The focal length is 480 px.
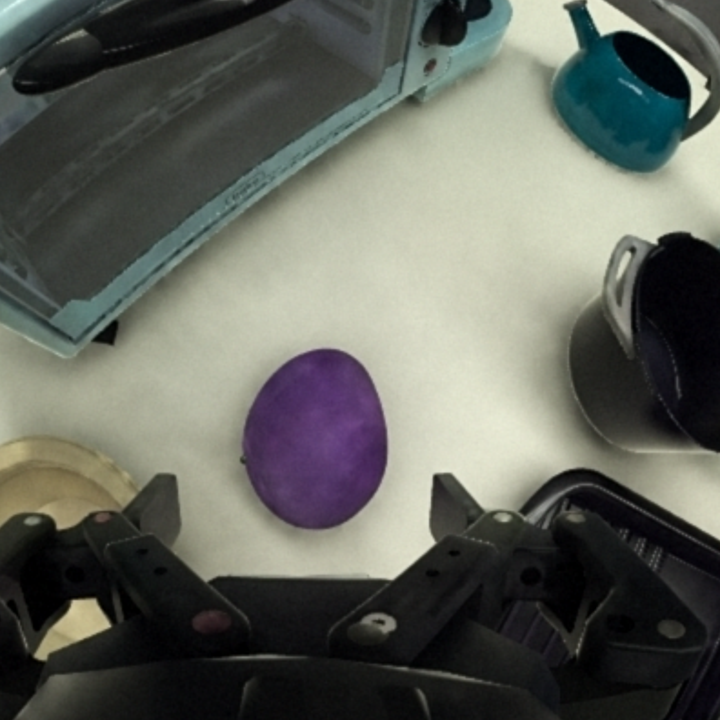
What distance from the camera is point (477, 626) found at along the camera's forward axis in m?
0.072

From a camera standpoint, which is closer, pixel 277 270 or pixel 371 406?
pixel 371 406

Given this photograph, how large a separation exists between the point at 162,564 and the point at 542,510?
203 millimetres

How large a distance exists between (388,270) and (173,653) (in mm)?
250

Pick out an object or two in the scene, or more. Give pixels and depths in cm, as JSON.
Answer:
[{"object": "teal kettle", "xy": [624, 82], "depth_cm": 27.1}, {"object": "black saucepan", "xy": [664, 339], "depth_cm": 28.9}, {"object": "light blue oven", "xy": [286, 17], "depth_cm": 15.7}, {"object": "purple egg-shaped toy", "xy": [297, 453], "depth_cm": 19.1}]

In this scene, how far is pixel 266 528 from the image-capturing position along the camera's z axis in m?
0.242

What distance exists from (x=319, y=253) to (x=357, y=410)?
0.120 metres

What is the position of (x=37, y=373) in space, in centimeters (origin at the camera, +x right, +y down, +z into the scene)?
(-20.2, 0.8, 25.0)

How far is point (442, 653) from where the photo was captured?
0.064 metres

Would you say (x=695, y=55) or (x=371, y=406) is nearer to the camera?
(x=371, y=406)

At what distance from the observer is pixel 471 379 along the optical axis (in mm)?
272

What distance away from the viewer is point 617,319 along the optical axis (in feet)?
0.657

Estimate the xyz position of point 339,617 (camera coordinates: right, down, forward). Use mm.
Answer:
(-3, 45, 74)

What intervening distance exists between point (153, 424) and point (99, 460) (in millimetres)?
48

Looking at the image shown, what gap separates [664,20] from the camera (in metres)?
0.488

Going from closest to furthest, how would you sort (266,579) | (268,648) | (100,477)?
(268,648)
(266,579)
(100,477)

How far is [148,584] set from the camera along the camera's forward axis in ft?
0.226

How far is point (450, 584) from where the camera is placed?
0.246 feet
